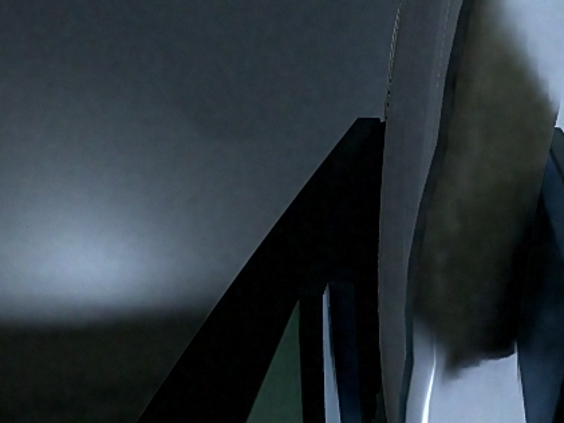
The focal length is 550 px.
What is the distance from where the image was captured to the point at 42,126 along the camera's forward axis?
157 mm

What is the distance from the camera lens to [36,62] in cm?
14.8

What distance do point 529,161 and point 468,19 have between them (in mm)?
20

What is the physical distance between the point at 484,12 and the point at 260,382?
2.7cm

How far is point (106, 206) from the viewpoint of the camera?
0.18 m

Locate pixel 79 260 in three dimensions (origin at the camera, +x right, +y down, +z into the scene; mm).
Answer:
(-72, 16, 184)

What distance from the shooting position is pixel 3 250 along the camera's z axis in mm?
160

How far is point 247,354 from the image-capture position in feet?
0.12

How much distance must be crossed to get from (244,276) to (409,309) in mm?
13

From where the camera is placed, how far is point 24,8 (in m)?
0.14

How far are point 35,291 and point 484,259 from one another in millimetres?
166

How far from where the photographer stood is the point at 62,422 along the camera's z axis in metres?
0.19

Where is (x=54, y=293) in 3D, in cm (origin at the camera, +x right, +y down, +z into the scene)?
(-8.1, 2.7, 18.0)

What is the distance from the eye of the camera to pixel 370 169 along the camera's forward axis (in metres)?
0.06

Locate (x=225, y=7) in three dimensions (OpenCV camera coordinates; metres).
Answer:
(-0.023, -0.073, 0.190)

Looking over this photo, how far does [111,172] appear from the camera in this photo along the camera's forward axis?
182mm
